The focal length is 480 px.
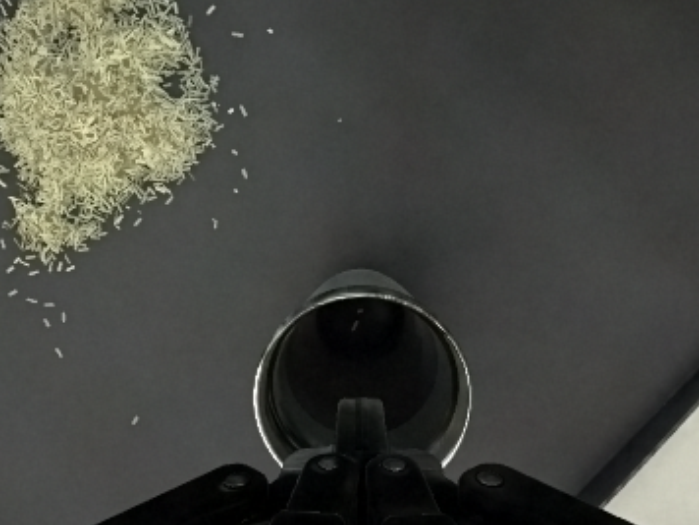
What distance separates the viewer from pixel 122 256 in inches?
11.79

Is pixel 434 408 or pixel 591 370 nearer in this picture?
pixel 434 408

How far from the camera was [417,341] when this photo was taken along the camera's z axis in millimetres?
240

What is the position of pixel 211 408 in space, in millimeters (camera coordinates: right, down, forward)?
(-89, 95, 308)

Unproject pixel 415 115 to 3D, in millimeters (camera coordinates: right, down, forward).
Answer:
(39, -85, 289)

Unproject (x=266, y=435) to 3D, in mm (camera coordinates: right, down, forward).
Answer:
(-28, 59, 161)

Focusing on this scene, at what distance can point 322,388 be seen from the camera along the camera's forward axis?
232 mm

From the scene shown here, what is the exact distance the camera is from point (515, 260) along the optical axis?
296 millimetres

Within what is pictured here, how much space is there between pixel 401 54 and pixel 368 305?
14.7 centimetres

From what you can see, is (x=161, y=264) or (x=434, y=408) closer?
(x=434, y=408)

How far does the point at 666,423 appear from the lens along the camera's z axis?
0.943 ft

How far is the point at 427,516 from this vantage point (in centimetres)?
7.5

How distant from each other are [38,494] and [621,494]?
0.39 m

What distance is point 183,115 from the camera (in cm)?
28.8

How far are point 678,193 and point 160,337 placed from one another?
0.33m

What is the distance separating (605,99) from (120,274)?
30.9 cm

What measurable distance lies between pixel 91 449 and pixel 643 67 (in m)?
0.41

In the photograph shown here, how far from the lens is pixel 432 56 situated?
285 millimetres

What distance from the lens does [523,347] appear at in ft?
0.99

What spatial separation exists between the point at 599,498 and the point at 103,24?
40.7 centimetres
